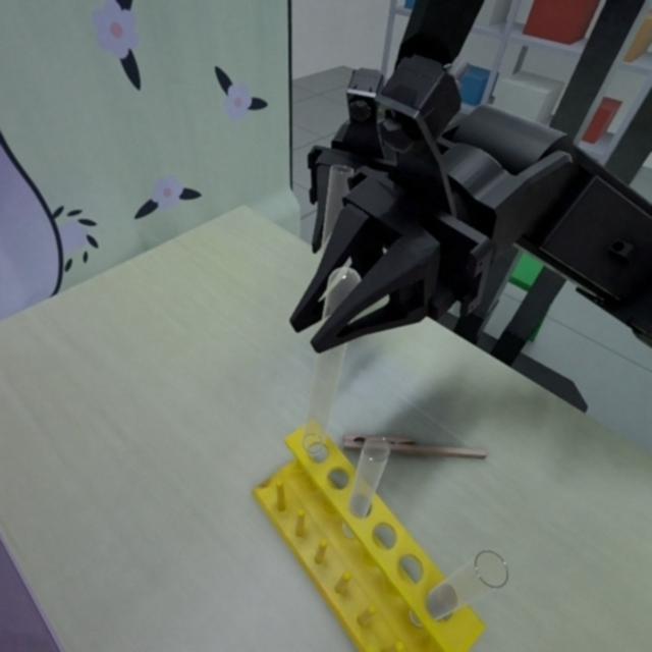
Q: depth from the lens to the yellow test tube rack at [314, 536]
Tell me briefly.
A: 42cm from the camera.
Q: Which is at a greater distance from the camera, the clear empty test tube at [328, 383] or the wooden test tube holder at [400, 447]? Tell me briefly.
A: The wooden test tube holder is further away.
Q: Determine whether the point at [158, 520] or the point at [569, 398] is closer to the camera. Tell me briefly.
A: Pretty sure it's the point at [158, 520].
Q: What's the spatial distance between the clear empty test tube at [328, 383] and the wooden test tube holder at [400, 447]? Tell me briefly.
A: Estimated: 25cm.
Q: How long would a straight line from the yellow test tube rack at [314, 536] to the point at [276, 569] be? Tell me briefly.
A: approx 5cm
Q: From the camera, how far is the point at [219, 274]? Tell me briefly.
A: Depth: 71cm.
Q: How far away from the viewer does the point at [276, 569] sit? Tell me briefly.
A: That's 41cm.
